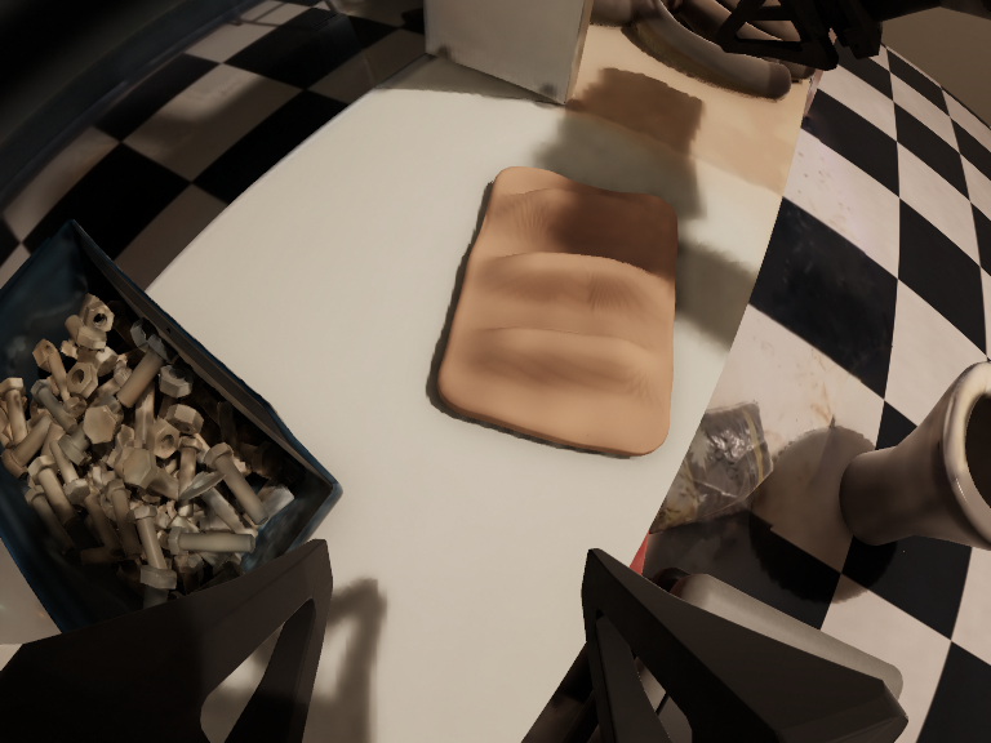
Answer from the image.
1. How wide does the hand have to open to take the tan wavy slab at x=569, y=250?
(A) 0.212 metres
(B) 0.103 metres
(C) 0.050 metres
B
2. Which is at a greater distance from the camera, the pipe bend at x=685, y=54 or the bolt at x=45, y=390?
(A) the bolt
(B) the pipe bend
B
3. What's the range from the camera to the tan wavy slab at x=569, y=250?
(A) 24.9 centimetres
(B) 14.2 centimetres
A
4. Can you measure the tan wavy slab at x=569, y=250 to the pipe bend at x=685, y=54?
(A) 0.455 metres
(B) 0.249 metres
B
